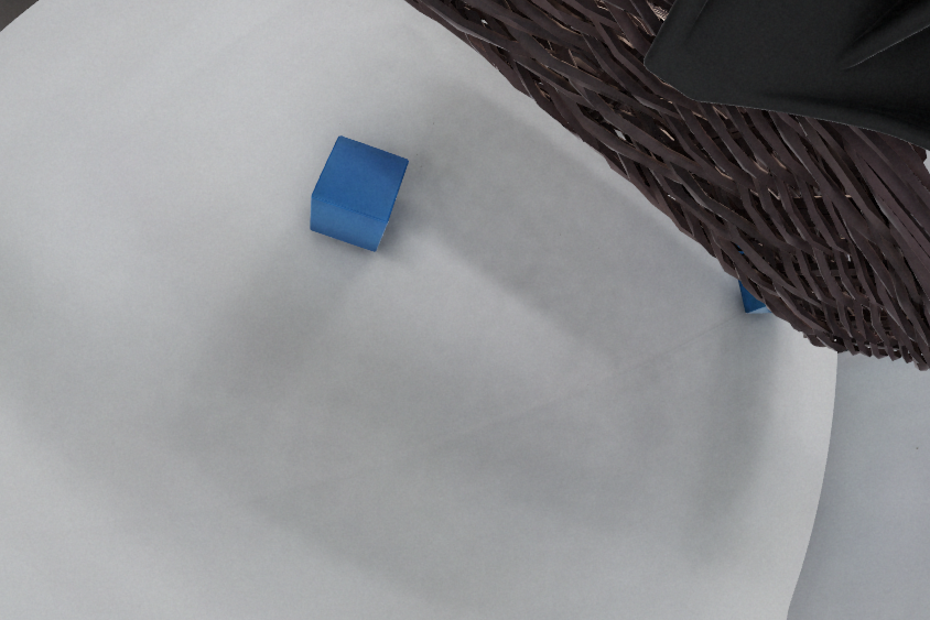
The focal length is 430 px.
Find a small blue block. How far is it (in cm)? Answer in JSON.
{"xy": [369, 200], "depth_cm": 14.8}
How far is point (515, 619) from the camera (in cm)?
13.9
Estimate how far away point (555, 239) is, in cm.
20.9
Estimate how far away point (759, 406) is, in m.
0.23
